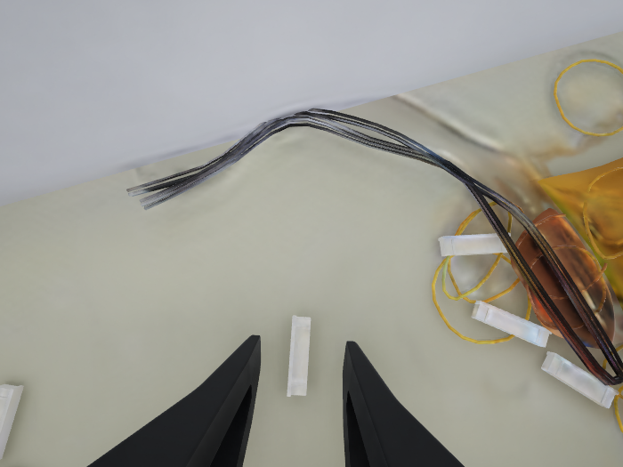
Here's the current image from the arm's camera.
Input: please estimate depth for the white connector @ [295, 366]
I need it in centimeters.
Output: 12.9 centimeters
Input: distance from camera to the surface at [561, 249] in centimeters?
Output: 13.8 centimeters
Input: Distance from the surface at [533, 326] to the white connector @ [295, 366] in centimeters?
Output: 10.0 centimeters
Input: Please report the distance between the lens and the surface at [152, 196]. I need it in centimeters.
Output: 13.7 centimeters
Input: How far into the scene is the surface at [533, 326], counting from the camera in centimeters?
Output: 13.2 centimeters
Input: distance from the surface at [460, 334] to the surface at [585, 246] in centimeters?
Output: 7.1 centimeters
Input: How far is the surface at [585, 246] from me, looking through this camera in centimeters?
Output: 14.3 centimeters
